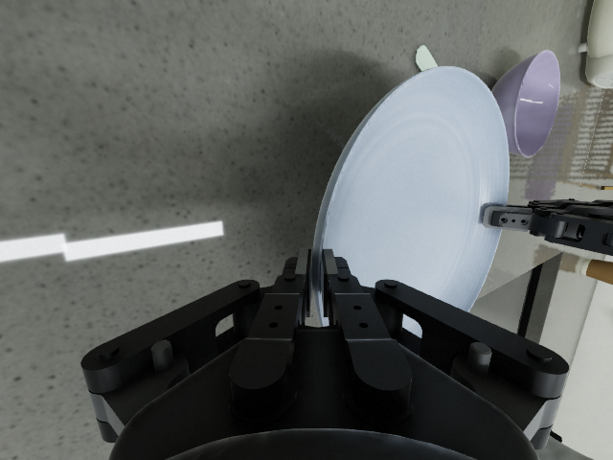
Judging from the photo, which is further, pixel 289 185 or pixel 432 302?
pixel 289 185

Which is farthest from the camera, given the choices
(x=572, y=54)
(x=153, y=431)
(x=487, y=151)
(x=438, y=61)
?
(x=572, y=54)

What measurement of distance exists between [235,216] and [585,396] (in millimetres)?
1908

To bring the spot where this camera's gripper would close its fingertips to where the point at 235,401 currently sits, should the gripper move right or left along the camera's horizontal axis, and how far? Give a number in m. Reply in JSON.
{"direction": "left", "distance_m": 0.020}

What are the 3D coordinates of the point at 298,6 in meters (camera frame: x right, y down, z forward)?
(-0.006, -0.183, 0.225)

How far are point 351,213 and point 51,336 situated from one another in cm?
21.8

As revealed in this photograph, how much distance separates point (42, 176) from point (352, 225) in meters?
0.19

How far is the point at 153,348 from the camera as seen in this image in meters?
0.08

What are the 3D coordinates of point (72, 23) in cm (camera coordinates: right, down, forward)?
(-13.4, -11.8, 15.8)

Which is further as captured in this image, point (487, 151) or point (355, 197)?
point (487, 151)

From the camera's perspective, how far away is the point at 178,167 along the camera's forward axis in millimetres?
204

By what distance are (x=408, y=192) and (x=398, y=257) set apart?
5.2 centimetres

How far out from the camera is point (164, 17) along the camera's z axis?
180mm

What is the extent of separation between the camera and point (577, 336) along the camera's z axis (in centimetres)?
122.6

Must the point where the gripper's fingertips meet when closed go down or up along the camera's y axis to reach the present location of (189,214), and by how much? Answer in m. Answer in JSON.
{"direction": "up", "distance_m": 0.035}

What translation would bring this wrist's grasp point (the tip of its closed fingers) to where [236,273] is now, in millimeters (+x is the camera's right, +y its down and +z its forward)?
(-69, 17, 95)

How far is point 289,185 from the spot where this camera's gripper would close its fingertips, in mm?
124

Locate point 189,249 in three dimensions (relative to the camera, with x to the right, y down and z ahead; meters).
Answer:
(-0.094, 0.016, 0.222)

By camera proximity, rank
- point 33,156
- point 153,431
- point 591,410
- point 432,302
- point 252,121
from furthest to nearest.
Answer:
point 591,410, point 252,121, point 33,156, point 432,302, point 153,431

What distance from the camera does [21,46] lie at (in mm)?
149

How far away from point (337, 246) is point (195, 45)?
0.17m

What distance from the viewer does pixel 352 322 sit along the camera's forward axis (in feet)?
0.26

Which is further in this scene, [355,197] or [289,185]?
[289,185]

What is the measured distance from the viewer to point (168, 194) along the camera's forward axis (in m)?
0.20

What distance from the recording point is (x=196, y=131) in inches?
8.09

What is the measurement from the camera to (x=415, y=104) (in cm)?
19.1

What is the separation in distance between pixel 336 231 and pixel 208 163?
116mm
